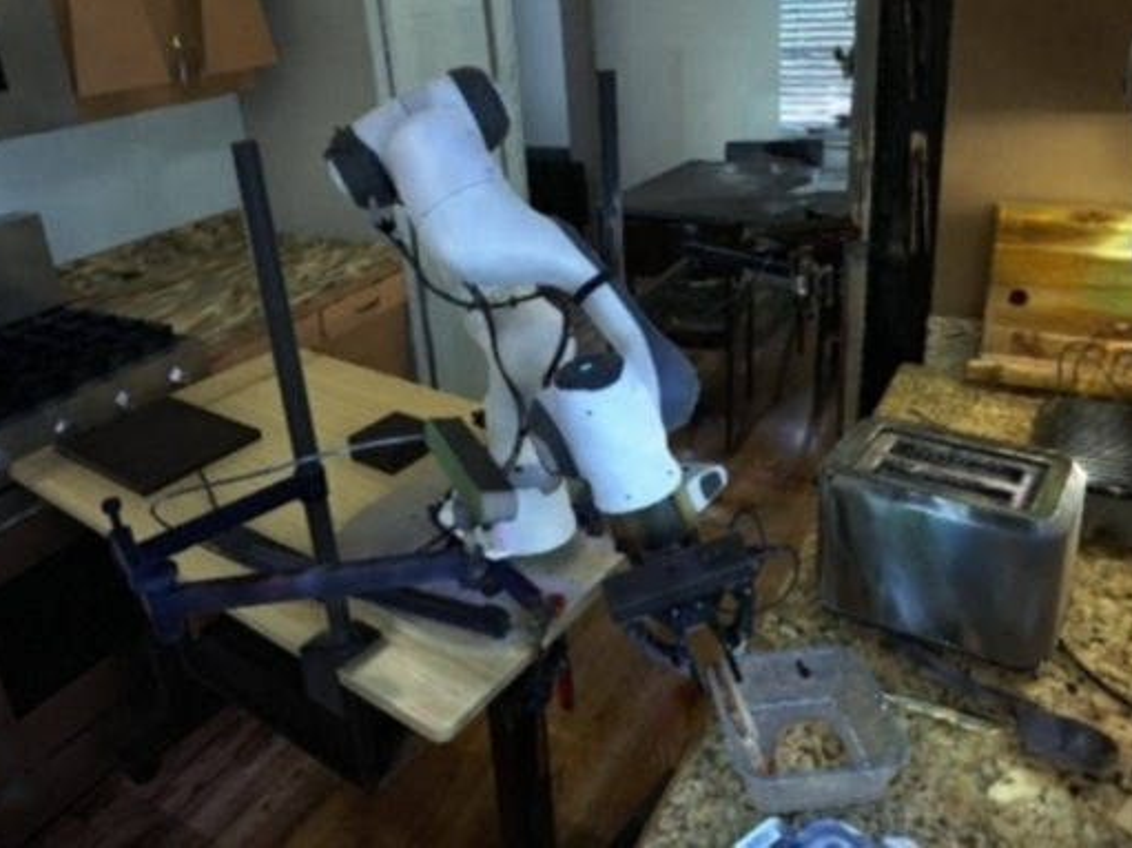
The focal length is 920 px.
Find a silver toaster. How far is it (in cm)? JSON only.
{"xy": [978, 570], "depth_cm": 96.5}
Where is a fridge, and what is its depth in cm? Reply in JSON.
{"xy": [858, 260], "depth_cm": 177.9}
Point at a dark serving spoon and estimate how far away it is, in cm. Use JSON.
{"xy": [1055, 740], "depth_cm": 91.4}
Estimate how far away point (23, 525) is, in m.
1.862
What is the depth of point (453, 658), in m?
1.222
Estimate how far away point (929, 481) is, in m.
1.061
